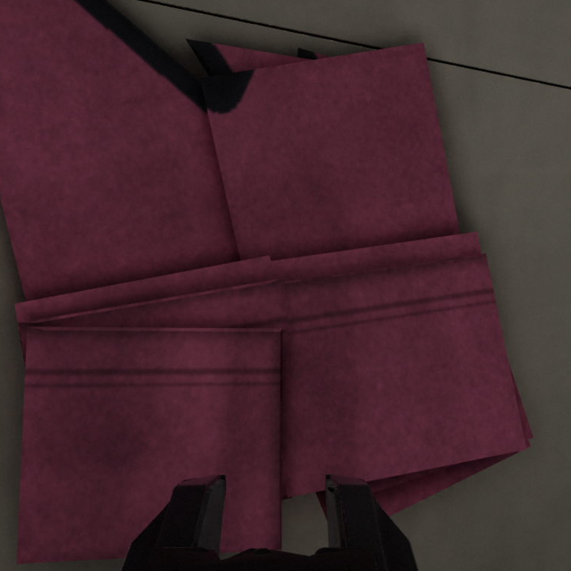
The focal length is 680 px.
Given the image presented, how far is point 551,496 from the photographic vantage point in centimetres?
30.9

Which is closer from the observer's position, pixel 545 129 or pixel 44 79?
pixel 44 79

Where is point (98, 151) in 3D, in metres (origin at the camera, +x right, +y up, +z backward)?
(-0.068, 0.049, -0.248)

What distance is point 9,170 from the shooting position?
245 mm

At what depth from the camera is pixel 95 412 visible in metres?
0.22

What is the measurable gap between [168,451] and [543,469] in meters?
0.18

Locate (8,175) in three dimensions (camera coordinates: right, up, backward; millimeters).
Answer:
(-99, 39, -245)

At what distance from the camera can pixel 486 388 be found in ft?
0.82

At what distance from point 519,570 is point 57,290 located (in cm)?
23.6

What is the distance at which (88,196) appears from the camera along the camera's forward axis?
0.25 metres

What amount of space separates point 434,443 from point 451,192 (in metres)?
0.10

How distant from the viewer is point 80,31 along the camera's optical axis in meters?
0.24

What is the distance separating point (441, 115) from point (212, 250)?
0.12 metres

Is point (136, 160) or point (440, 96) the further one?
point (440, 96)

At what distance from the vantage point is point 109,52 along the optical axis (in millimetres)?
247

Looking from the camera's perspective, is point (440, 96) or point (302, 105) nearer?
point (302, 105)

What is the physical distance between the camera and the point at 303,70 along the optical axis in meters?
0.26
